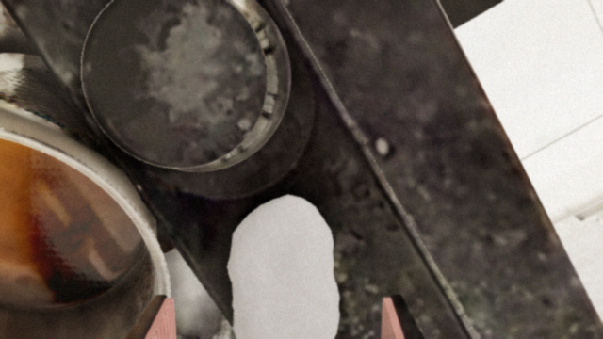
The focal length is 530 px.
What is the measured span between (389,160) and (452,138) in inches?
0.99

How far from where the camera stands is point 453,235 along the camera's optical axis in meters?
0.213

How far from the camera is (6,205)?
11.32 inches

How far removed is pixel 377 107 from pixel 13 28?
26.6 centimetres

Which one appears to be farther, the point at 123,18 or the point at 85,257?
the point at 85,257

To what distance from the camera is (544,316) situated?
22.2 cm

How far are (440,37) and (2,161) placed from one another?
0.754 ft

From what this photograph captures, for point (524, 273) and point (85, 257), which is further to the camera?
point (85, 257)

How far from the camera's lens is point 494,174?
20.7 cm

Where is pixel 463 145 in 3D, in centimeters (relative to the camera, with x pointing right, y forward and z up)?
(6.2, 20.4, 0.9)

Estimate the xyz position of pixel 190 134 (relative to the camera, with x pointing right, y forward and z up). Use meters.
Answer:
(-0.042, 0.205, 0.014)

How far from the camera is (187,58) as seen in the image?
0.197m

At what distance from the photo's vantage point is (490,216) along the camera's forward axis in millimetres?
211

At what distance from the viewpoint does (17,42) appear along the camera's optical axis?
0.328 meters

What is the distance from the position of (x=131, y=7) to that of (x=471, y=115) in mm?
131

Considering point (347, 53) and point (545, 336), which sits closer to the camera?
point (347, 53)

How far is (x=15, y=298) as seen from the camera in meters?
0.301
